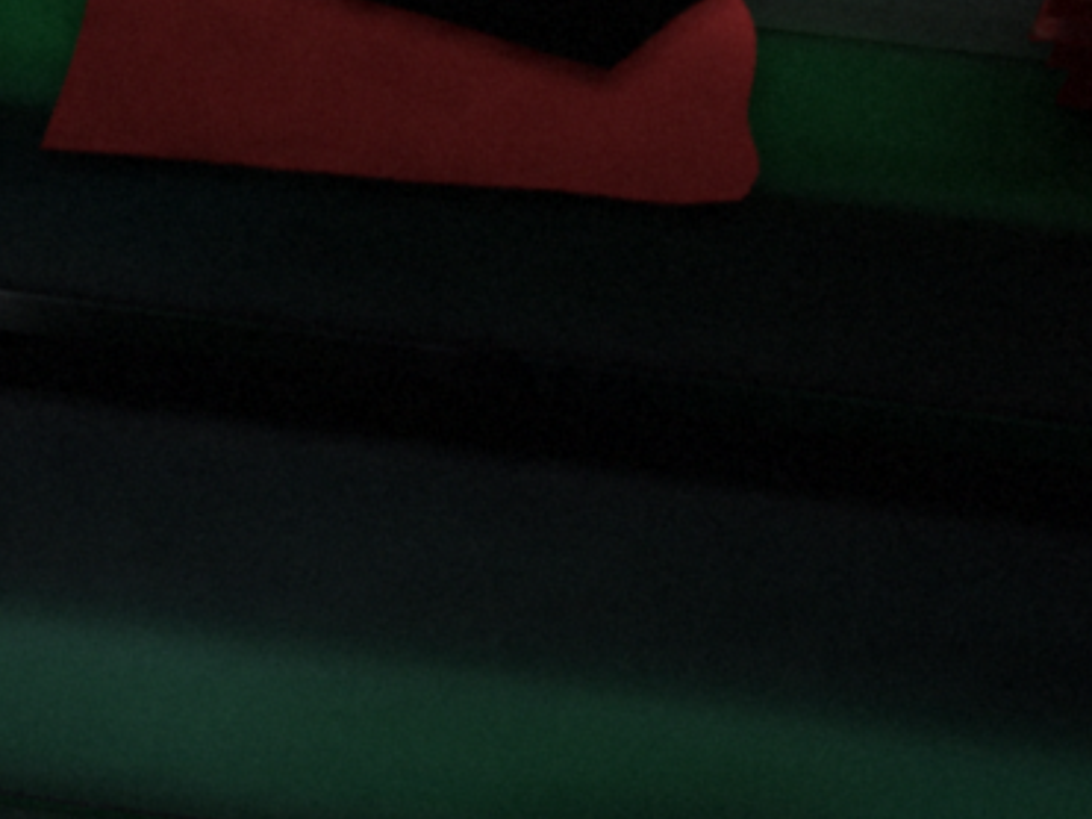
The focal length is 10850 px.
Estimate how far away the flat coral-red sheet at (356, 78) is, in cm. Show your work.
Real size ≈ 28.0 cm
Endpoints: (71, 62), (747, 101)
Size in pixels = √((747 − 71)² + (101 − 62)²) = 677 px
Distance = focal length × real size / size in pixels = 10850 × 28.0 / 677 = 448.7 cm
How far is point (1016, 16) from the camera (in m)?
4.51
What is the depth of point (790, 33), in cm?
450.2
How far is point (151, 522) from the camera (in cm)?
416.8
